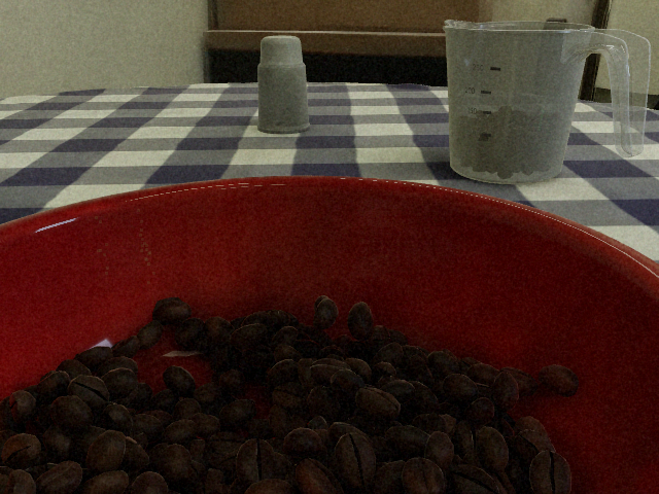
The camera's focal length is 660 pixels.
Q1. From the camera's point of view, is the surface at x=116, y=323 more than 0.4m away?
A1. no

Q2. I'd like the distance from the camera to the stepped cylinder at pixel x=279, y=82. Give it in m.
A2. 0.494

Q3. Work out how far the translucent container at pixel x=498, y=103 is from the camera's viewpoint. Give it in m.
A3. 0.357

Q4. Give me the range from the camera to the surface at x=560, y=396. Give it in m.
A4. 0.149

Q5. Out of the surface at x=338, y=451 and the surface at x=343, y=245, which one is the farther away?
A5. surface at x=343, y=245

